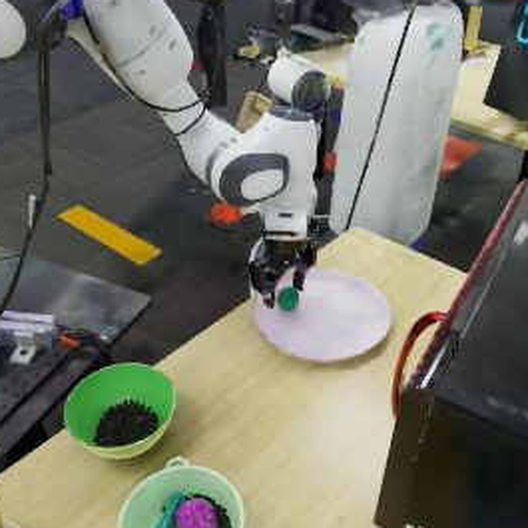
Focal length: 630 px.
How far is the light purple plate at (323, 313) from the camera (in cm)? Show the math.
Actual size ≈ 24.8 cm
Edges: (253, 315), (392, 315)
Apparent size = 392 − 253 = 139 px
Depth = focal length × actual size / apparent size = 630 × 24.8 / 139 = 112.4 cm
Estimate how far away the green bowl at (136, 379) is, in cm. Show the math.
Actual size ≈ 15.0 cm
Edges: (84, 446), (160, 370)
Apparent size = √((160 − 84)² + (446 − 370)²) = 107 px
Depth = focal length × actual size / apparent size = 630 × 15.0 / 107 = 88.3 cm
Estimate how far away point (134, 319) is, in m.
1.21
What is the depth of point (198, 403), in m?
0.99
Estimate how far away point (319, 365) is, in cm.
105.5
